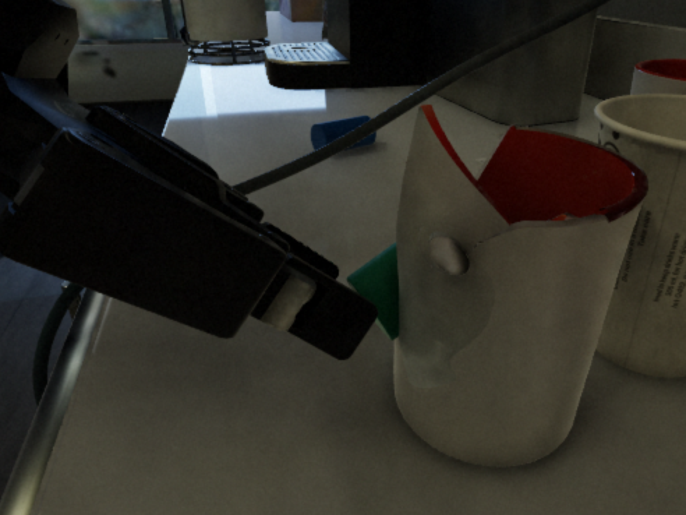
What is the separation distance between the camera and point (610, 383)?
0.232 metres

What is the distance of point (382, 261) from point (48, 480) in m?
0.148

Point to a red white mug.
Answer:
(550, 284)

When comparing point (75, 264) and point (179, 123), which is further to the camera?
point (179, 123)

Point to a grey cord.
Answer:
(432, 87)

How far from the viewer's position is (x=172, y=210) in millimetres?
116

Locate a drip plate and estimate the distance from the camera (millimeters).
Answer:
(273,53), 816 millimeters

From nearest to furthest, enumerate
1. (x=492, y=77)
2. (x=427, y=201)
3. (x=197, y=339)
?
1. (x=427, y=201)
2. (x=197, y=339)
3. (x=492, y=77)

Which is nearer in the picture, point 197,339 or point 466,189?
point 466,189

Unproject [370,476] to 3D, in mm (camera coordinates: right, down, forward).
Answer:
(11, 82, 198)

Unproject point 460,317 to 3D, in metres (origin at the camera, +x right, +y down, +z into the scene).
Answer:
(0.038, 0.019, 0.164)

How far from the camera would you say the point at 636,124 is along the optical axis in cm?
24.1

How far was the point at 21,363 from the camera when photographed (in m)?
1.592

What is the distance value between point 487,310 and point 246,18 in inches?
37.04

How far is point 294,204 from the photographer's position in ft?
1.361

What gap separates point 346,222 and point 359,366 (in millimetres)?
155

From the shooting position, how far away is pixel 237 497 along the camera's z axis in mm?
194

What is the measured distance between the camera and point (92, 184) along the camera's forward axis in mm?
107

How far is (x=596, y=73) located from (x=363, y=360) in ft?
2.168

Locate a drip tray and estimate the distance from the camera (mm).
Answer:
[317,74], 762 mm

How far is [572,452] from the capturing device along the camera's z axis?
201mm
